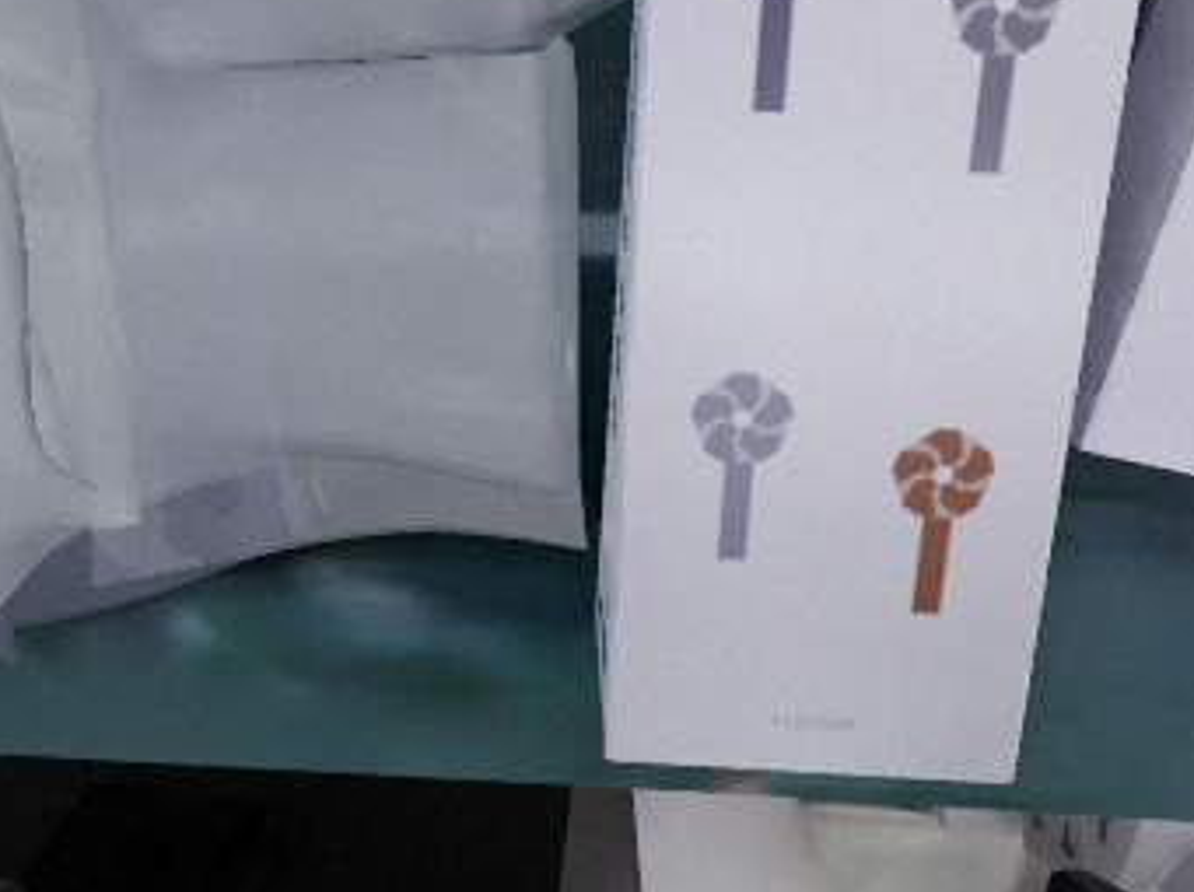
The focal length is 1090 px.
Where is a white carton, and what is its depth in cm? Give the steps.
Position in the image: (838, 152)
Edges: (620, 249), (1091, 286)
Apparent span = √((1091 − 620)² + (286 − 249)²) = 472 px
Real span ≈ 7.3 cm
Distance from the camera = focal length × real span ÷ apparent span = 1090 × 7.3 ÷ 472 = 16.9 cm
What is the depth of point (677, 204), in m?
0.167
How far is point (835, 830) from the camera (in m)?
1.097
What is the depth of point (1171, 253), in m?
0.166
